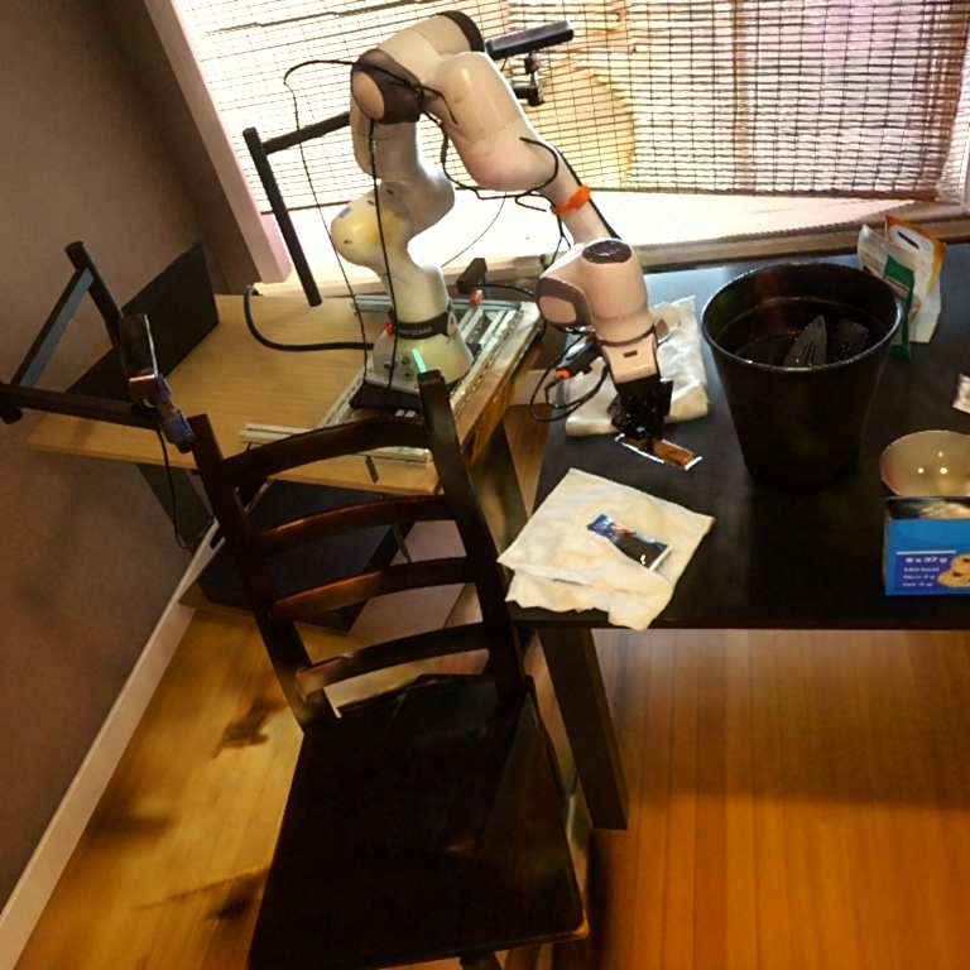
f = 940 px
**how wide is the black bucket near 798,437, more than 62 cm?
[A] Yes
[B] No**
B

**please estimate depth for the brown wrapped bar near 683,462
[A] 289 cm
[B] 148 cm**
B

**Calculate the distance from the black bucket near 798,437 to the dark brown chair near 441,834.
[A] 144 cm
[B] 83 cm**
B

